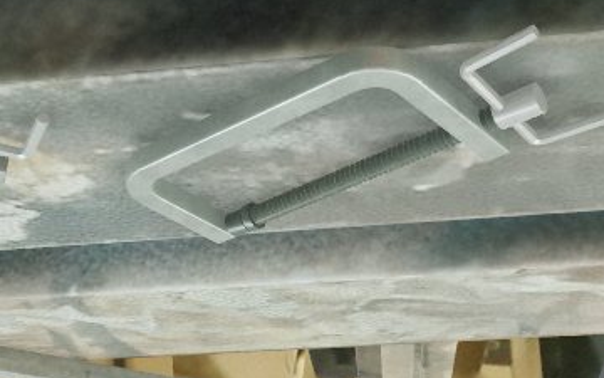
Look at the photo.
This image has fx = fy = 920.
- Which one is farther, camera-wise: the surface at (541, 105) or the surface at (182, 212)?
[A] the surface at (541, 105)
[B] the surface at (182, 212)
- [B]
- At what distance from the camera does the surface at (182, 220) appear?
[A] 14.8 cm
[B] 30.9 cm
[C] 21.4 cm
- [B]
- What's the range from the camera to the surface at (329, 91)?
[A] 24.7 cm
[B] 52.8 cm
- [A]
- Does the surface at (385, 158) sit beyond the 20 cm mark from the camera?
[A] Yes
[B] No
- [A]
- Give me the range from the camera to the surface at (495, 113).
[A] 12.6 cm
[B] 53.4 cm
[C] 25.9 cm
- [C]
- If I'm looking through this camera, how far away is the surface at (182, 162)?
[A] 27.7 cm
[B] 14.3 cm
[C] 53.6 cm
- [A]
